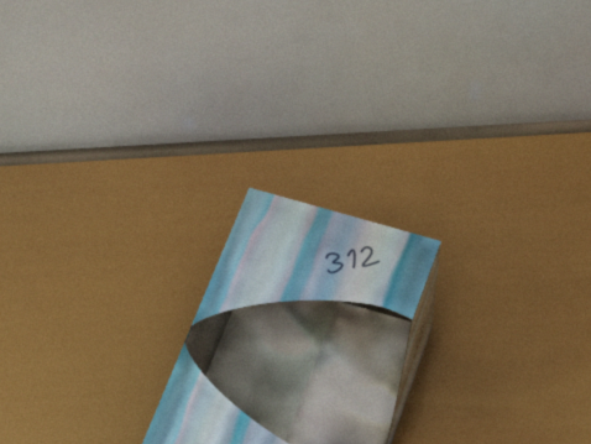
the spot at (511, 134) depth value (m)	1.7
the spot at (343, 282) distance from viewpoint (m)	1.6
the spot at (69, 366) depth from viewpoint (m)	1.6
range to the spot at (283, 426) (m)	1.6
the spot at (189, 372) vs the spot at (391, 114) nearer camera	spot at (189, 372)
